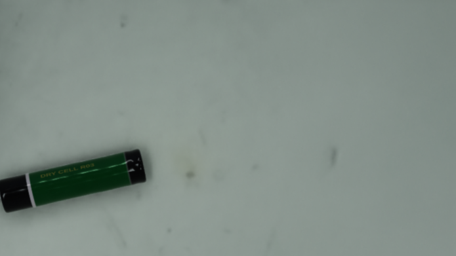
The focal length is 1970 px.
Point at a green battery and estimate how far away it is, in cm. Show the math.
Location: (111, 178)
Endpoints: (66, 164), (74, 198)
Apparent size = sqrt((74 - 66)^2 + (198 - 164)^2) = 35 px
Real size: about 1.0 cm
Depth = focal length * real size / apparent size = 1970 * 1.0 / 35 = 56.3 cm
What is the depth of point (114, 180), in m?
0.576
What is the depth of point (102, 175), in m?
0.575
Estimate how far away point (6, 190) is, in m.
0.576
